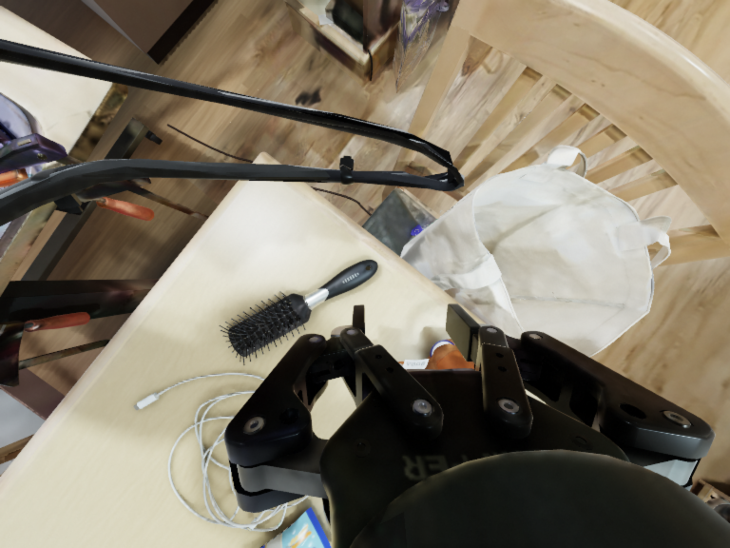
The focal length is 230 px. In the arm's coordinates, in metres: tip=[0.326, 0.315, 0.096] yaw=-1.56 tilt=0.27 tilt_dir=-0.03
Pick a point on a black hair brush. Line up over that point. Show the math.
Black hair brush: pixel (263, 328)
Spot straight below the gripper: (382, 295)
Offset right in the image ~ -0.163 m
Offset up in the image ~ -0.041 m
Image right, in the arm's axes = (cos(yaw), sin(yaw)) = (cos(-1.56), sin(-1.56)) = (0.011, -1.000)
Image up, in the arm's axes = (-sin(yaw), cos(yaw)) = (1.000, 0.011)
Move = offset right * image right + offset up * image up = -0.163 * (0.011, -1.000) + (-0.041) * (1.000, 0.011) = (-0.043, 0.163) m
Goal = tip + move = (0.326, 0.315) + (-0.043, 0.163) = (0.283, 0.478) m
Distance to move = sqrt((-0.043)**2 + 0.163**2) = 0.169 m
Already lined up (within 0.02 m)? 0.169 >= 0.02, so no
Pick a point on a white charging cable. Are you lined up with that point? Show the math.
White charging cable: pixel (143, 403)
Spot straight below the gripper: (382, 295)
Offset right in the image ~ -0.333 m
Offset up in the image ~ -0.144 m
Image right, in the arm's axes = (cos(yaw), sin(yaw)) = (cos(-1.56), sin(-1.56)) = (0.011, -1.000)
Image up, in the arm's axes = (-sin(yaw), cos(yaw)) = (1.000, 0.011)
Move = offset right * image right + offset up * image up = -0.333 * (0.011, -1.000) + (-0.144) * (1.000, 0.011) = (-0.148, 0.331) m
Goal = tip + move = (0.326, 0.315) + (-0.148, 0.331) = (0.178, 0.646) m
Distance to move = sqrt((-0.148)**2 + 0.331**2) = 0.363 m
Lined up (within 0.02 m)? 0.363 >= 0.02, so no
